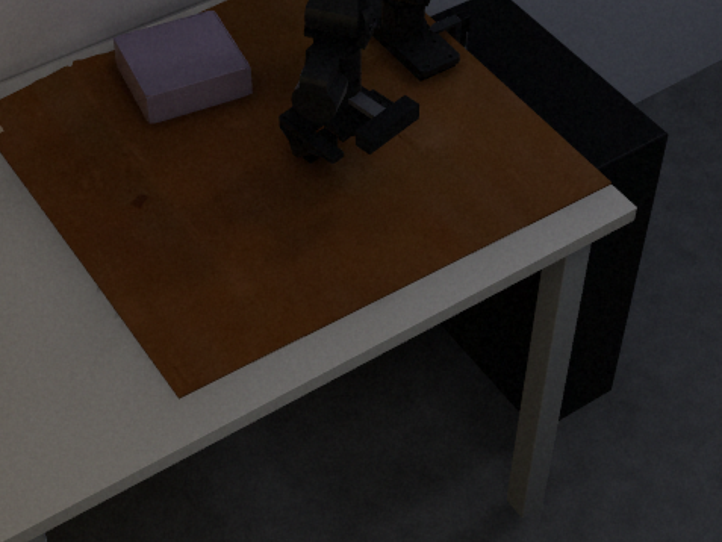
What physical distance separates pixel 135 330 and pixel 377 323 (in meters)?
0.292

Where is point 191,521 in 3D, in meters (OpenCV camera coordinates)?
(-0.280, 0.412, 2.430)

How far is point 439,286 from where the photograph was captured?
1806 mm

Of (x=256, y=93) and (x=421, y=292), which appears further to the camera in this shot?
(x=256, y=93)

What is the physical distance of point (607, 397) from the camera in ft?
8.545

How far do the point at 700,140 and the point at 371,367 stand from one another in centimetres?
92.8

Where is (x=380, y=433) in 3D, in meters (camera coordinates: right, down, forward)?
(0.035, 0.282, 2.548)

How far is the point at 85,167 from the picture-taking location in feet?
6.334

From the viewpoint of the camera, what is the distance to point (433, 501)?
2459mm

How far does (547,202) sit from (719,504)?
824 millimetres

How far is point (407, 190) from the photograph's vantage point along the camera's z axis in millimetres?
1910

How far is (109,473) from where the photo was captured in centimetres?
162.3

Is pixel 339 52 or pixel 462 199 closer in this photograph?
pixel 339 52

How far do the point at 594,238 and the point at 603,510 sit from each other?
2.381 ft

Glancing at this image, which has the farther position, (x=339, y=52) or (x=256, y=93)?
(x=256, y=93)

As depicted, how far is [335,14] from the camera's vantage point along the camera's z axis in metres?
1.699

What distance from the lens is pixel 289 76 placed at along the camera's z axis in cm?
205.7

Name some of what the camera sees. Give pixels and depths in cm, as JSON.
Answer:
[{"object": "light purple box", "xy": [161, 59], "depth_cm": 199.8}]
